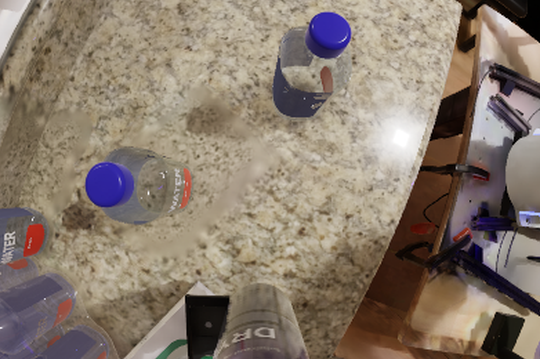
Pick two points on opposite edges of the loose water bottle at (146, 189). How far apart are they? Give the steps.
Real span ≈ 5.7 cm
Edge pixels: (145, 223), (149, 150)
Span in pixels = √((149 − 145)² + (223 − 150)²) = 73 px
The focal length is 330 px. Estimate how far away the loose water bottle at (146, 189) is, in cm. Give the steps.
Distance = focal length × real span / span in pixels = 330 × 5.7 / 73 = 25.8 cm
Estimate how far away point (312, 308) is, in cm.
37.5
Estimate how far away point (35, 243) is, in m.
0.333
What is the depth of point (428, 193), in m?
1.245
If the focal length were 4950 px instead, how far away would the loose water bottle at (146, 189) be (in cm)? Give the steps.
Distance = focal length × real span / span in pixels = 4950 × 5.7 / 73 = 386.5 cm
